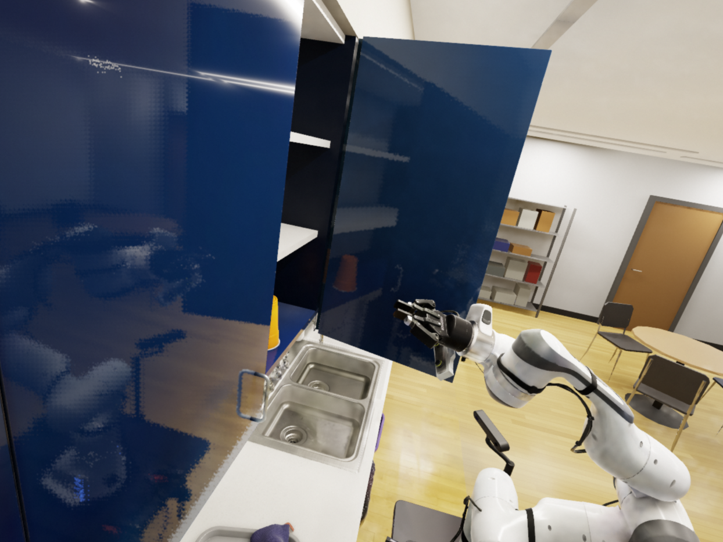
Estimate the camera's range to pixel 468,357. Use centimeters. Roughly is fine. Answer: ~81 cm
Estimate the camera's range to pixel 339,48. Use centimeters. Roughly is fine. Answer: ~91 cm
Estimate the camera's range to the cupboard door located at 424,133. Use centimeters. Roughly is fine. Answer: ~89 cm
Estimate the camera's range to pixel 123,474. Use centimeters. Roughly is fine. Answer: ~36 cm
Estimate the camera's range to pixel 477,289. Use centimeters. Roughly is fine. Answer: ~93 cm
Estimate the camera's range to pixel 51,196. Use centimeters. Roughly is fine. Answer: ~23 cm
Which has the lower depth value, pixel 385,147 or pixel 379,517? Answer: pixel 385,147
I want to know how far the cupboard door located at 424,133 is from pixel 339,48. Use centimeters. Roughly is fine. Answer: ~31 cm
